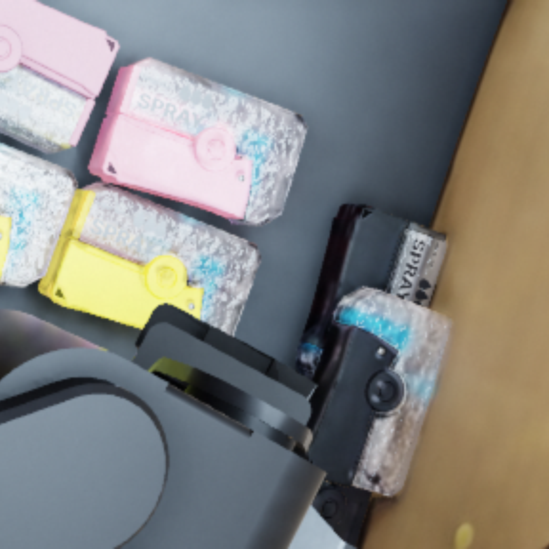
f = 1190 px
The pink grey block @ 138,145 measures 5.6 centimeters across.
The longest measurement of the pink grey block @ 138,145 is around 9.2 centimeters.
